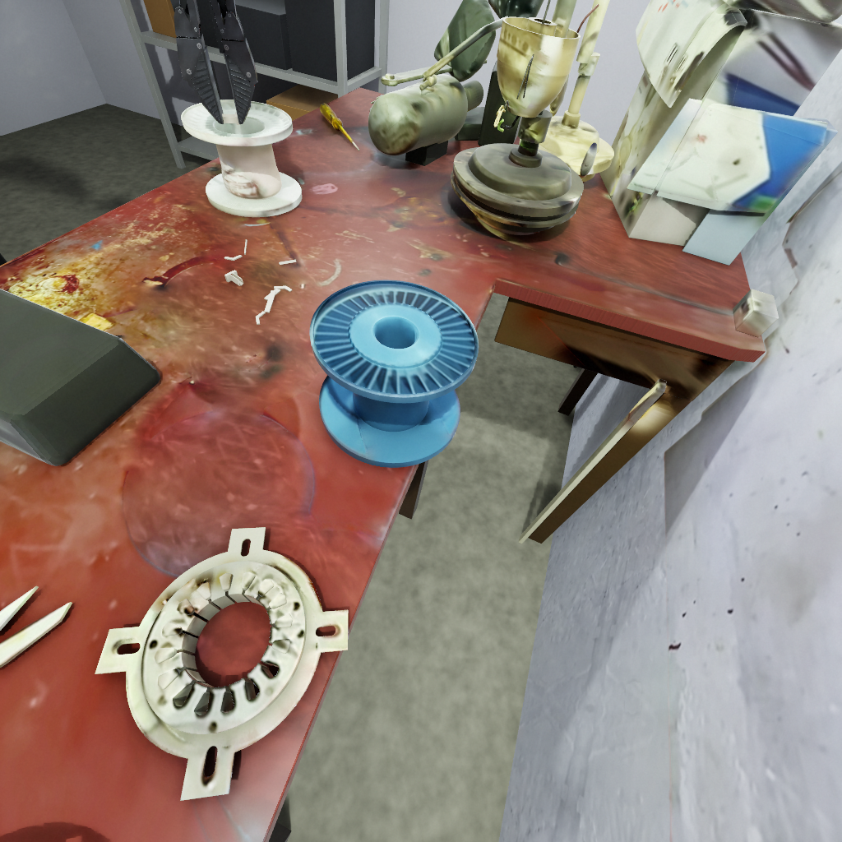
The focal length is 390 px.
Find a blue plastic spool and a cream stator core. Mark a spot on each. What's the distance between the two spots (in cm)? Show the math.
Blue plastic spool: pixel (410, 385), depth ≈ 27.6 cm
Cream stator core: pixel (287, 590), depth ≈ 25.4 cm
Offset across the image ≈ 15.7 cm
Depth offset = 27.6 - 25.4 = 2.2 cm
Straight-line distance = √(offset across the image² + depth offset²) = √(15.7² + 2.2²) = 15.9 cm
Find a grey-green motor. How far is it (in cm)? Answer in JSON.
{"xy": [411, 124], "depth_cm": 61.1}
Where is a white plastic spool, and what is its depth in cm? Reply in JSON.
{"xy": [255, 169], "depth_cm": 53.5}
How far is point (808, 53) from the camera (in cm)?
45.9
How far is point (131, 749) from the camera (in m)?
0.22
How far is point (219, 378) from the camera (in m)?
0.38
